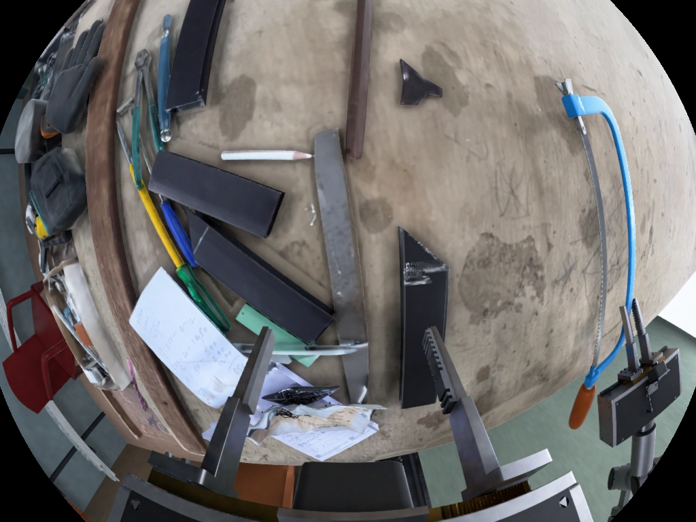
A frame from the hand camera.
Is the gap between the camera and the blue hacksaw at [582, 104] smaller than 30 centimetres? (yes/no)
yes
how far away is the white notepad at [179, 345] from the camera in this shot
I need it in centimeters. Answer in a sentence.
The white notepad at [179, 345] has a depth from the camera of 21.2 centimetres.
Camera-to-pixel [102, 232] range in centimeters? Answer in a sentence.
Pixel [102, 232] has a depth from the camera of 18.7 centimetres.
The long wooden batten at [107, 256]: less than 40 centimetres from camera? (yes/no)
yes
how far away is the white notepad at [179, 345] from the long wooden batten at [107, 256]
I need it in centimeters. Answer in a sentence.
distance from the long wooden batten at [107, 256] to the white notepad at [179, 345] is roughly 13.4 centimetres
distance from the blue hacksaw at [582, 104] to the flat grey metal strip at [343, 222] in centimeters? Answer in a sentence.
The direct distance between the blue hacksaw at [582, 104] and the flat grey metal strip at [343, 222] works out to 26.4 centimetres.
From the camera, how far is pixel [352, 21] in centimeters? Answer in a sentence.
In this image, the depth of pixel [352, 21] is roughly 15.8 centimetres.
